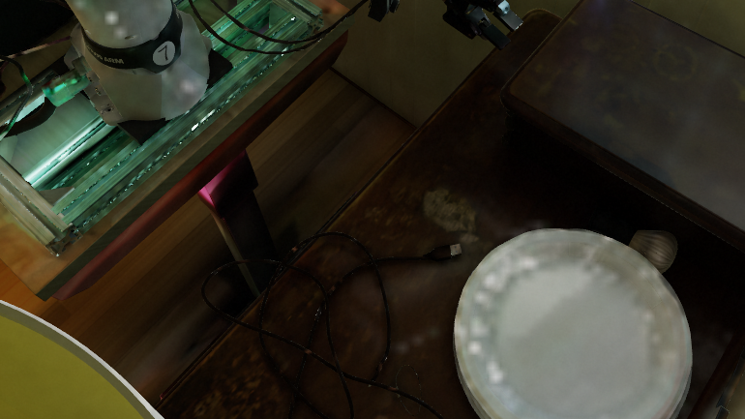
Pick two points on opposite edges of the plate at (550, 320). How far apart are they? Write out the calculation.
Physical size ≈ 25.6 cm
Edge pixels: (454, 342), (690, 342)
Size in the image = 690 - 454 = 236 px
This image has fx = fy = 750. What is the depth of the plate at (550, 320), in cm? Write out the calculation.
Distance from the camera = focal length · physical size / size in the image = 750 · 25.6 / 236 = 81.4 cm
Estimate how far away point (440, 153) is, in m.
1.01
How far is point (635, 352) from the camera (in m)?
0.82
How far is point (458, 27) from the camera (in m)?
1.09
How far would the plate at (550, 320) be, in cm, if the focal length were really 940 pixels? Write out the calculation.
Distance from the camera = focal length · physical size / size in the image = 940 · 25.6 / 236 = 102.0 cm
